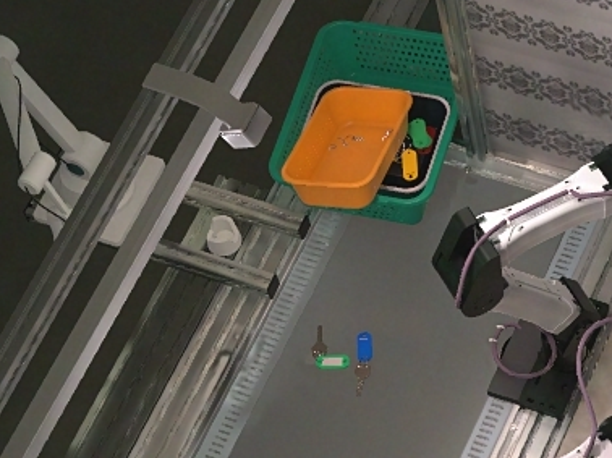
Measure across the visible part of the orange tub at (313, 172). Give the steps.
Actual span ≈ 14.6 cm
Edge pixels: (307, 122), (390, 165)
Span in pixels = √((390 − 307)² + (165 − 122)²) = 93 px
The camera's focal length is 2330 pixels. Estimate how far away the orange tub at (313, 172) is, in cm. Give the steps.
Depth = focal length × actual span ÷ span in pixels = 2330 × 14.6 ÷ 93 = 365.8 cm
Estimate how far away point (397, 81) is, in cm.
371.8
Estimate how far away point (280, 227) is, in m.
3.591
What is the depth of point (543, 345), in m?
3.370
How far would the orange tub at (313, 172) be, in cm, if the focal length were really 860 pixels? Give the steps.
Depth = focal length × actual span ÷ span in pixels = 860 × 14.6 ÷ 93 = 135.0 cm
